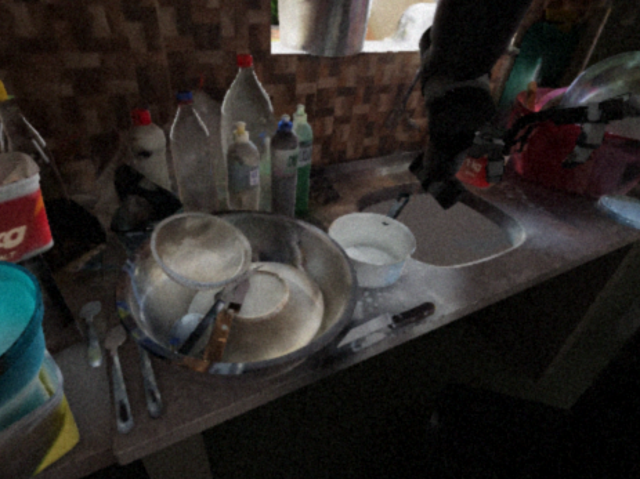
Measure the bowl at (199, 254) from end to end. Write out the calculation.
Actual size ≈ 15.6 cm
Opposite edges: (152, 251), (251, 251)
Apparent size = 251 − 152 = 99 px
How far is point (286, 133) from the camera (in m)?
0.703
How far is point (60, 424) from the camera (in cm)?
39.9
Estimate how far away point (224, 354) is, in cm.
52.8
